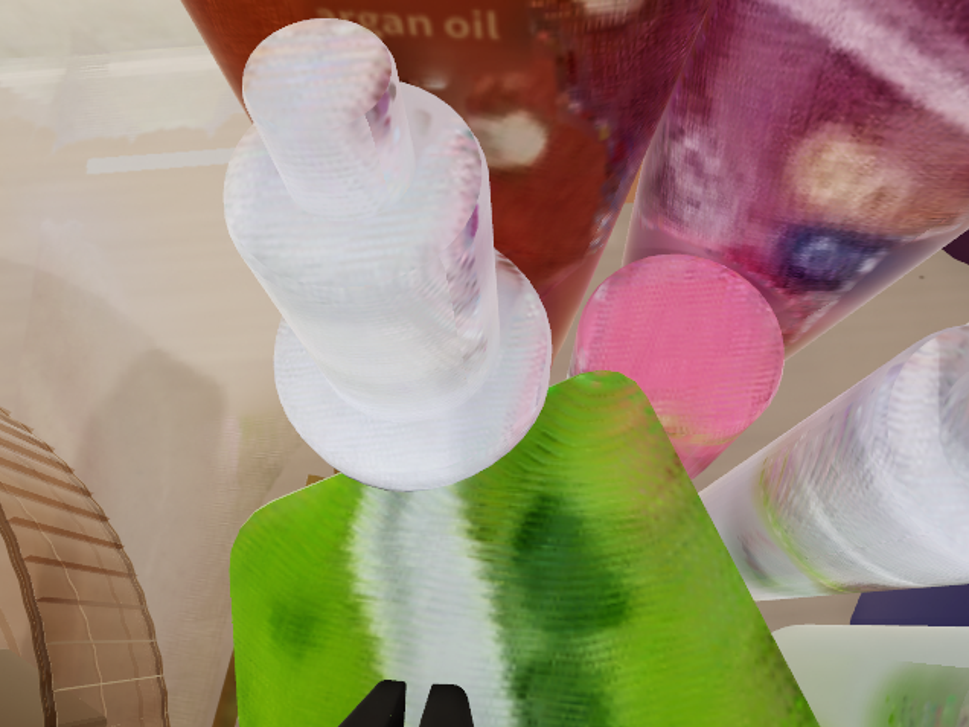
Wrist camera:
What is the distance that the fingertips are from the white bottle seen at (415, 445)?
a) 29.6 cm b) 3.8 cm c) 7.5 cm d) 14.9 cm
b) 3.8 cm
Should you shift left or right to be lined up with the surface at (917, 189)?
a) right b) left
a) right
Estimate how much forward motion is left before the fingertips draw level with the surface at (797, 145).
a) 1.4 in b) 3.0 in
a) 1.4 in
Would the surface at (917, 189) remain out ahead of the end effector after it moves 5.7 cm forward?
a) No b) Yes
a) No
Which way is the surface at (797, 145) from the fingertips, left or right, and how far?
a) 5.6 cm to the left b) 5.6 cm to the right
b) 5.6 cm to the right
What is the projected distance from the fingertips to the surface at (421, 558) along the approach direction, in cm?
0.6 cm
